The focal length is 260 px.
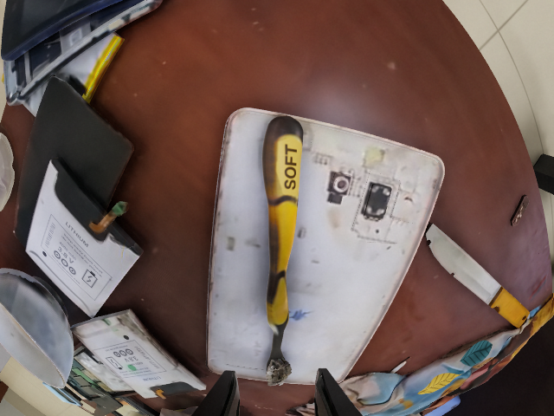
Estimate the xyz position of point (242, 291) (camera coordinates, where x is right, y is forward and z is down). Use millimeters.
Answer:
(-19, 134, 46)

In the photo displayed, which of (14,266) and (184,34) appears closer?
(184,34)

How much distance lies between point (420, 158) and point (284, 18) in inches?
3.51

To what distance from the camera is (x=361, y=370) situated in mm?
168

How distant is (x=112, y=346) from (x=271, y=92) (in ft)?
0.64

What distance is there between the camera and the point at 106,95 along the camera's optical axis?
99 millimetres

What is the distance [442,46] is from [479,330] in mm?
227

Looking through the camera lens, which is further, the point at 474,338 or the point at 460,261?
the point at 474,338

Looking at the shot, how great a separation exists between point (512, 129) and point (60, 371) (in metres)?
0.33

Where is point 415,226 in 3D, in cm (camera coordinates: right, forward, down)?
(7.3, 12.0, 1.0)

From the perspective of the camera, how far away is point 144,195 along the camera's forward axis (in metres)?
0.12

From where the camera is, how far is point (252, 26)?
90 millimetres

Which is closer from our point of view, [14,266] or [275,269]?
[275,269]

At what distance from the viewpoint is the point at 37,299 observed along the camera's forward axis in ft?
0.37

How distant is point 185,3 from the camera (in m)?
0.09

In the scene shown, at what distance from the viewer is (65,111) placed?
0.09 meters

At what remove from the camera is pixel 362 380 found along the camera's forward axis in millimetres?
166
